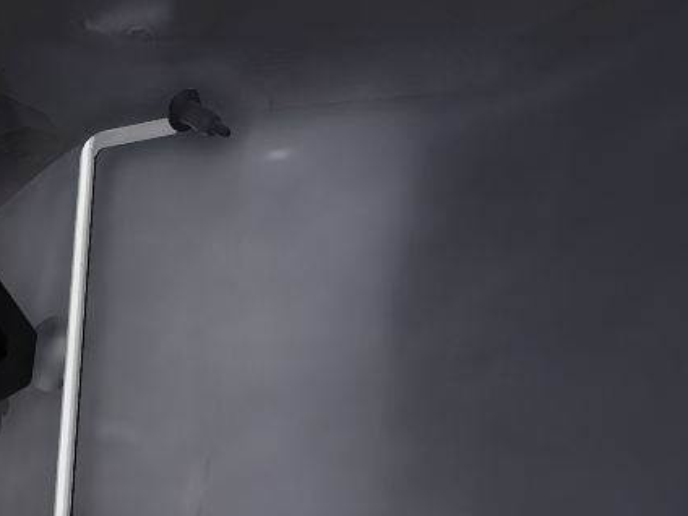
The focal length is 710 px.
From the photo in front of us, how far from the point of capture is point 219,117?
180 mm

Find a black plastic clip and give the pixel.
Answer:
(198, 117)

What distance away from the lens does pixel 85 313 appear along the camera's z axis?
0.176 meters

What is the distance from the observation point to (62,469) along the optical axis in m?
0.161

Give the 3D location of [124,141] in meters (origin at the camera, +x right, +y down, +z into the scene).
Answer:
(-0.061, -0.032, 0.191)

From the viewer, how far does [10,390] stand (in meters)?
0.158

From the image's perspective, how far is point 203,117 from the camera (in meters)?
0.178

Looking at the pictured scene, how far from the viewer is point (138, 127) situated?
18.8 centimetres

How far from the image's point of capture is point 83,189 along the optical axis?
186 millimetres

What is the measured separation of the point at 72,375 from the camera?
16.9 centimetres
